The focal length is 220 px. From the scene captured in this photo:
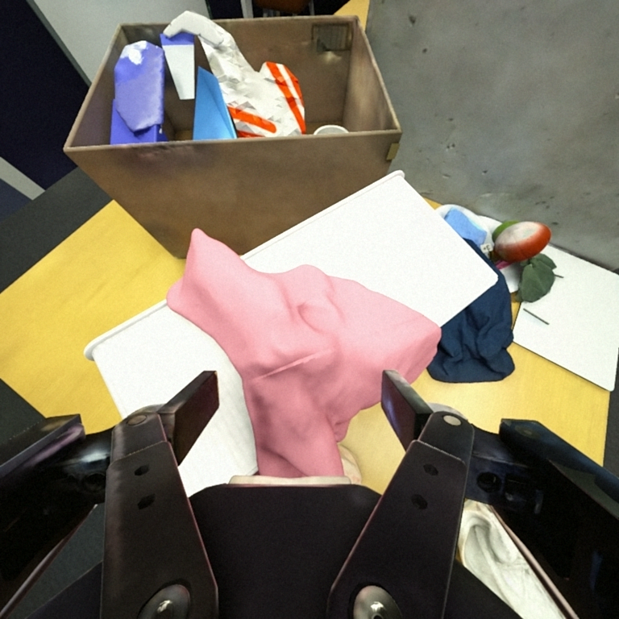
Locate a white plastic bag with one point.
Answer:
(265, 112)

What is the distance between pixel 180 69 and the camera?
40.6 centimetres

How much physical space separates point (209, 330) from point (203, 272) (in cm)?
4.8

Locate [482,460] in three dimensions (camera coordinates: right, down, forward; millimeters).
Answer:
(50, 44, 63)

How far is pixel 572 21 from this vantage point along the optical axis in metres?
0.31

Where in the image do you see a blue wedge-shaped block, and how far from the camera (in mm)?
[207,114], 369 mm

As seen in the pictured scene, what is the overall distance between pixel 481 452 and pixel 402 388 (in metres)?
0.03

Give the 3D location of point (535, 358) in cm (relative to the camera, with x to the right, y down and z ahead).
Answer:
(48.0, 10.4, 46.1)

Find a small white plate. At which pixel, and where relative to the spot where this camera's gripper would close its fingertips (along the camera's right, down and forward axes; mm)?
(442,209), offset (343, -294, 422)

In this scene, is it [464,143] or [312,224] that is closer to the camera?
[312,224]

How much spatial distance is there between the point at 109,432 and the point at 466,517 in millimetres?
500

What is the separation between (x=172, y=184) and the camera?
0.35 metres

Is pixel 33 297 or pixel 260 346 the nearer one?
pixel 260 346

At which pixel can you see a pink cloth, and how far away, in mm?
[319, 355], 141 mm

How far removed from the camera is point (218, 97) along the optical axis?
35.2 centimetres

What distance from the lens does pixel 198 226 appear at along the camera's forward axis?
44.4cm

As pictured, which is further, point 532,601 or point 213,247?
point 532,601

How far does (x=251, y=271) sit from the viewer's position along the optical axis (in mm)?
156

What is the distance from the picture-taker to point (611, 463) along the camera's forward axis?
1.02 m

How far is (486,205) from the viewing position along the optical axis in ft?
1.83

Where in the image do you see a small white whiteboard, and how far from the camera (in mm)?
(575,339), 471 mm

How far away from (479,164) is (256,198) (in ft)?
1.68
